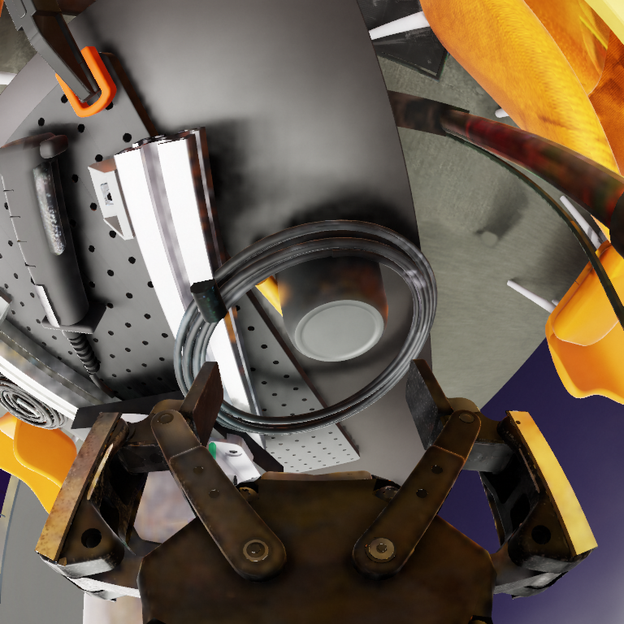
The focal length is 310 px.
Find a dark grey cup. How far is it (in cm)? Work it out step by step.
Position in the image: (331, 327)
Edge pixels: (282, 318), (386, 298)
Apparent size = √((386 - 282)² + (318 - 298)²) = 106 px
True size ≈ 6.5 cm
Depth = focal length · true size / apparent size = 310 · 6.5 / 106 = 19.0 cm
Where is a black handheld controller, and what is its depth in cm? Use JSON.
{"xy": [31, 173], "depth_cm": 11.5}
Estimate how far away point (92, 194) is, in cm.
16.1
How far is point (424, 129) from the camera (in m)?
0.18
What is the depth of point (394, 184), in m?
0.20
